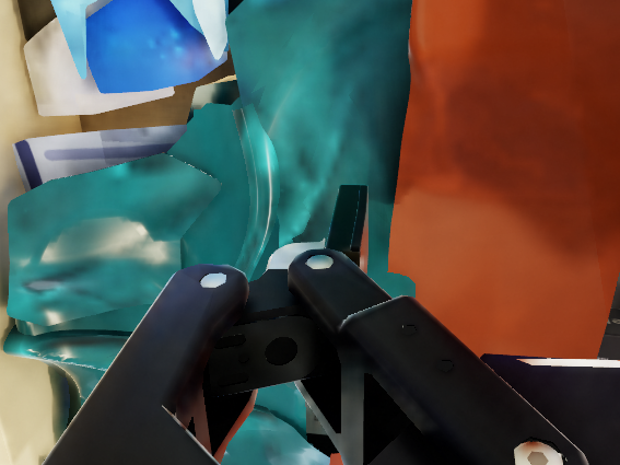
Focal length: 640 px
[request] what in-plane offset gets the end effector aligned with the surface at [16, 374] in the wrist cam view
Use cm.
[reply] 15.4 cm to the left and 6.8 cm down
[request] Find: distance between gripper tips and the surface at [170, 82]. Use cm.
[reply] 11.4 cm
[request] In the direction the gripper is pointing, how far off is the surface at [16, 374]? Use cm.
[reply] 1.3 cm
